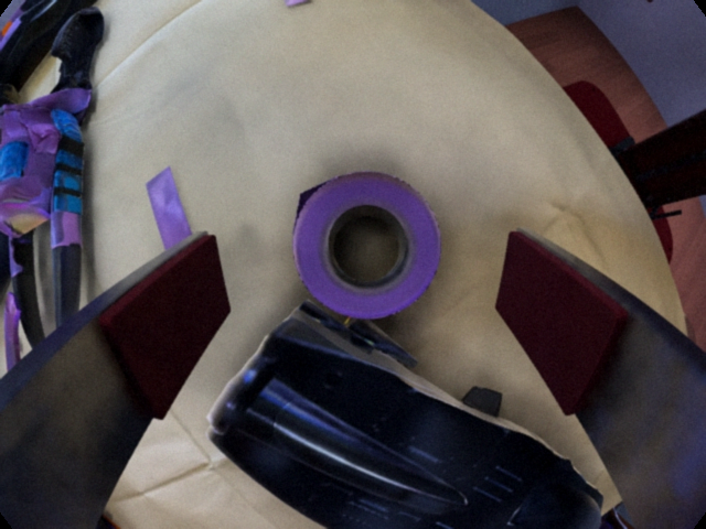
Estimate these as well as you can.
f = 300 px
Please report the distance between the lens and the spot at (415,409).
(A) 4.3 cm (B) 2.3 cm (C) 8.0 cm (D) 1.2 cm
Answer:
(C) 8.0 cm
Now find how far the spot at (30,186) is from the purple tape roll located at (339,195).
(A) 1.4 cm (B) 6.7 cm (C) 3.1 cm (D) 14.5 cm
Answer:
(D) 14.5 cm
From where this photo was taken, how far away is the spot at (289,468)?
(A) 5.1 cm (B) 8.1 cm
Answer:
(B) 8.1 cm
